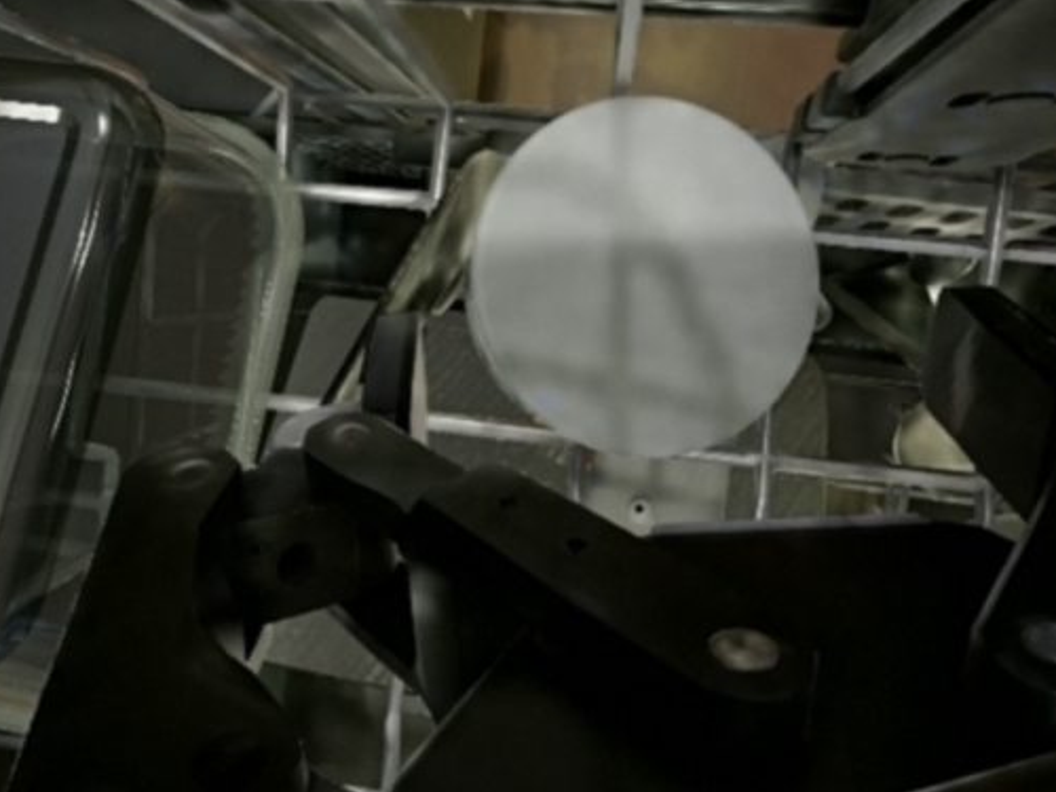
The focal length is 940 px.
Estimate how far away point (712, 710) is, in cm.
7.3
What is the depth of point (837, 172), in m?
0.322
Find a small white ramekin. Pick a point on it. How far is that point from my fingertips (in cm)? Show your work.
Where the fingertips would meet: pixel (659, 322), depth ≈ 17.4 cm
Small white ramekin: pixel (649, 218), depth ≈ 18.9 cm
Forward = object depth − fingertip depth = 18.9 − 17.4 = 1.5 cm
Right of the fingertips ≈ 0.1 cm
Down from the fingertips ≈ -2.2 cm
Straight-line distance = √(forward² + right² + down²) = √(1.5² + 0.1² + (-2.2)²) = 2.7 cm
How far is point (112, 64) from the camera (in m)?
0.222
